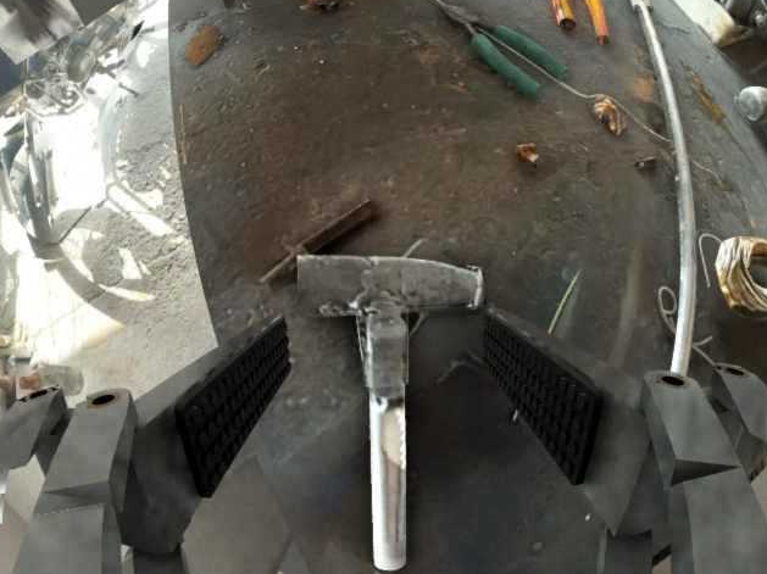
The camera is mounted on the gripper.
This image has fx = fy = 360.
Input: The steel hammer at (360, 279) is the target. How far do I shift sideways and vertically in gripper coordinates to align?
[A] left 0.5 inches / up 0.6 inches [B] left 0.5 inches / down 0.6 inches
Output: A
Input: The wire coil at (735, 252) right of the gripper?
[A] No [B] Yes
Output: B
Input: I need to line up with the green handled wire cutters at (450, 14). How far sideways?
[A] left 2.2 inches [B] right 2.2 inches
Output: B
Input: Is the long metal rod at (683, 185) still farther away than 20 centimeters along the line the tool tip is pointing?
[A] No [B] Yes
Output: A
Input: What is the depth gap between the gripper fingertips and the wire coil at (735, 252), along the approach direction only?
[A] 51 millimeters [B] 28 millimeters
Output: A
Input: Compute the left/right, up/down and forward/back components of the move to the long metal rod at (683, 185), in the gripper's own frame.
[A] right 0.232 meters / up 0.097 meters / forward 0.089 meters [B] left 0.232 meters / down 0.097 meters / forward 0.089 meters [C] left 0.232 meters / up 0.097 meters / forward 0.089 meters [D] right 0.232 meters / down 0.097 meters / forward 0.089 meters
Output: A
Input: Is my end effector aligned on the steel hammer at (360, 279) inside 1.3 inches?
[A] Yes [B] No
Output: A
